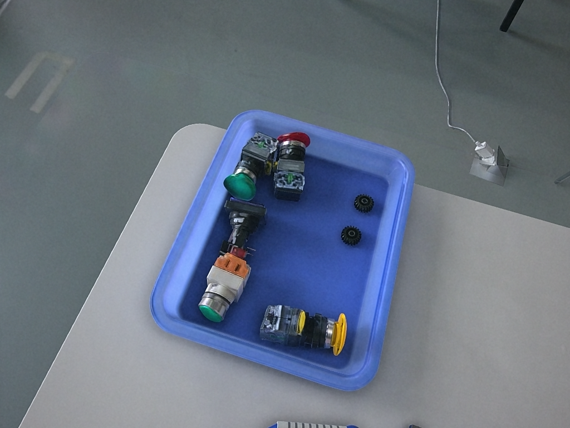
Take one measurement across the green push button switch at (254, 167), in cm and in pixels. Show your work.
Real size ≈ 3.5 cm
Opposite edges: (240, 159), (266, 174)
Apparent size = √((266 - 240)² + (174 - 159)²) = 30 px
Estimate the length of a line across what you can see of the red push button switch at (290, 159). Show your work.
Real size ≈ 7.7 cm
Opposite edges: (285, 199), (294, 132)
Apparent size = √((294 - 285)² + (199 - 132)²) = 68 px
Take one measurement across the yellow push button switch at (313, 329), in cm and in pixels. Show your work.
Real size ≈ 7.7 cm
Opposite edges: (263, 320), (346, 335)
Apparent size = √((346 - 263)² + (335 - 320)²) = 84 px
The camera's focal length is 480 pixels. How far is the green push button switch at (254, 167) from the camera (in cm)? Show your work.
Distance = focal length × real size / apparent size = 480 × 3.5 / 30 = 56.0 cm
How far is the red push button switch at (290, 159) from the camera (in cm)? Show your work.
Distance = focal length × real size / apparent size = 480 × 7.7 / 68 = 54.4 cm
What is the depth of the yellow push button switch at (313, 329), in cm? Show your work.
Distance = focal length × real size / apparent size = 480 × 7.7 / 84 = 44.0 cm
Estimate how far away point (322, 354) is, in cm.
47.0
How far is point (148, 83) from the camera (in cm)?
161.0
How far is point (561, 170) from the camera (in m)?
1.57
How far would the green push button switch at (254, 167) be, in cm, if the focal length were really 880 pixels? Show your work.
Distance = focal length × real size / apparent size = 880 × 3.5 / 30 = 102.7 cm
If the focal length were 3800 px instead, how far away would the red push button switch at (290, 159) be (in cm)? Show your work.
Distance = focal length × real size / apparent size = 3800 × 7.7 / 68 = 430.3 cm
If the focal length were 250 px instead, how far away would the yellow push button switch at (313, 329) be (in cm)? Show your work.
Distance = focal length × real size / apparent size = 250 × 7.7 / 84 = 22.9 cm
